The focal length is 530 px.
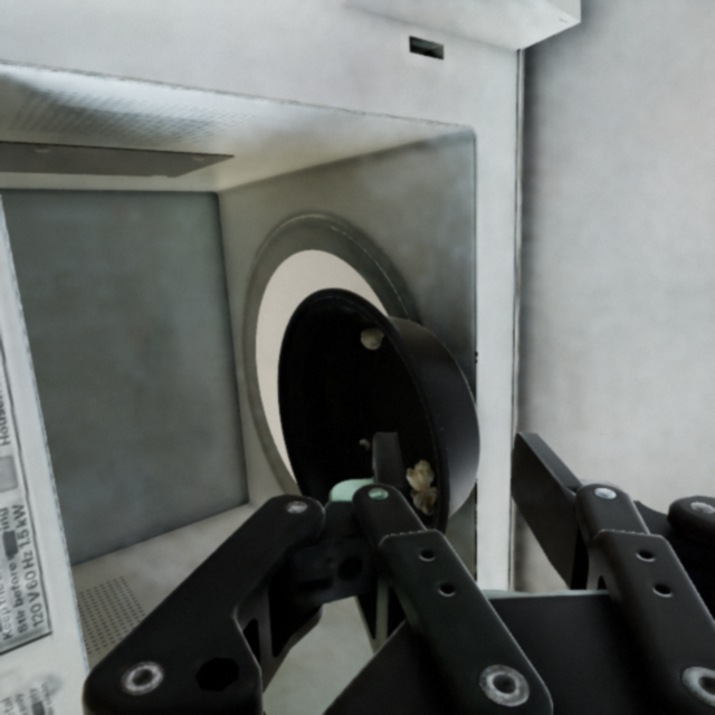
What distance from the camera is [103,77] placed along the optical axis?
173 millimetres

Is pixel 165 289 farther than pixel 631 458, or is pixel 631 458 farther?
pixel 165 289

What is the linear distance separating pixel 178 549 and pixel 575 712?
52.7 centimetres

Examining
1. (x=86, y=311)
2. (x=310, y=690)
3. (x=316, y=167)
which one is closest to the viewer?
(x=310, y=690)

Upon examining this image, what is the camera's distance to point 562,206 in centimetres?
31.0

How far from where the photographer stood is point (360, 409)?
40.8 cm

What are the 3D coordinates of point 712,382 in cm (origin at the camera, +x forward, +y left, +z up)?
(26.3, -17.5, -1.2)

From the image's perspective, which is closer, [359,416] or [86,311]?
[359,416]

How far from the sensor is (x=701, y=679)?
0.07 m

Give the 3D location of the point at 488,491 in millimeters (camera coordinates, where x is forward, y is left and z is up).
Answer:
(336, -83, -84)

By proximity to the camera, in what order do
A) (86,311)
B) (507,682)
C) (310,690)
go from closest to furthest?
(507,682)
(310,690)
(86,311)

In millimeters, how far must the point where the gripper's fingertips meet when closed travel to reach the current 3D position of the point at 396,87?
177

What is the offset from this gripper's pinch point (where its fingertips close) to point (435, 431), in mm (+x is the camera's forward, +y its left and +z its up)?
(87, -7, -3)

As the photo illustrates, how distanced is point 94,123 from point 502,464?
28.9 centimetres

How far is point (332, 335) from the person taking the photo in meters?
0.38

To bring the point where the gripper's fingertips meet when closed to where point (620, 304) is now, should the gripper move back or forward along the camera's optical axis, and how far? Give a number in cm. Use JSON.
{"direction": "forward", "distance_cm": 12.4}

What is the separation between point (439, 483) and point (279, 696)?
209 mm

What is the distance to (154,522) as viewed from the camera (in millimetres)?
558

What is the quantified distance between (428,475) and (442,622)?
265 millimetres

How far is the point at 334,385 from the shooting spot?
0.41 metres

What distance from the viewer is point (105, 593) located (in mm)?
469

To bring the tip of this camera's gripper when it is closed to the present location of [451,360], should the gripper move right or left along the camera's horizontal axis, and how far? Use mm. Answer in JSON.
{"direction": "right", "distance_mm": 24}

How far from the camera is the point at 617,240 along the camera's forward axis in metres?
0.29

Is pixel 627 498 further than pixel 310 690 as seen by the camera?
No

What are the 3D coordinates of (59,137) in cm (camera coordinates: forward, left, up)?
(26.1, 14.5, 10.7)

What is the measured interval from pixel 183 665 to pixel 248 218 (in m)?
0.47

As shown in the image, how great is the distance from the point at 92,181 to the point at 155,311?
0.14 metres
